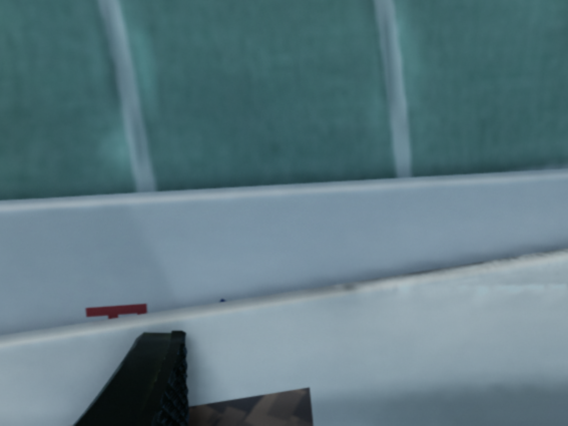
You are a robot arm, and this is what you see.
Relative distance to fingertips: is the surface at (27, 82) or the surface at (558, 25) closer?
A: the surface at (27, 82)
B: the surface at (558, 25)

B

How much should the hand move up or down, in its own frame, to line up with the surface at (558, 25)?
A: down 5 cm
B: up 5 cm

B

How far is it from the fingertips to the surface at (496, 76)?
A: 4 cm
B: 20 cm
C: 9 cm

A

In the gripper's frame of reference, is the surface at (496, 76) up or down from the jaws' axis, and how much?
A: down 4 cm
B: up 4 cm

B

